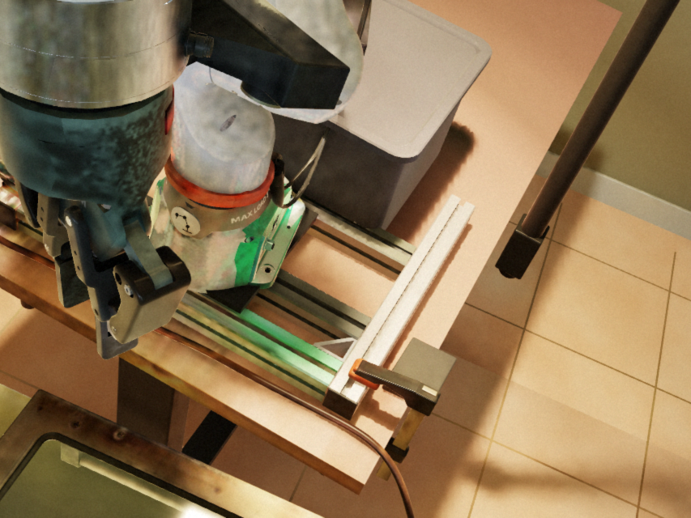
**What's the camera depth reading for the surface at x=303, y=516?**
73 cm

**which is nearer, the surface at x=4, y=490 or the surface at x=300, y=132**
the surface at x=4, y=490

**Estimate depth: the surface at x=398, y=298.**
114 cm

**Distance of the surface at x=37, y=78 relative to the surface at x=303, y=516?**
49 cm

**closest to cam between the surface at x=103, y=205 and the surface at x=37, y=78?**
the surface at x=37, y=78

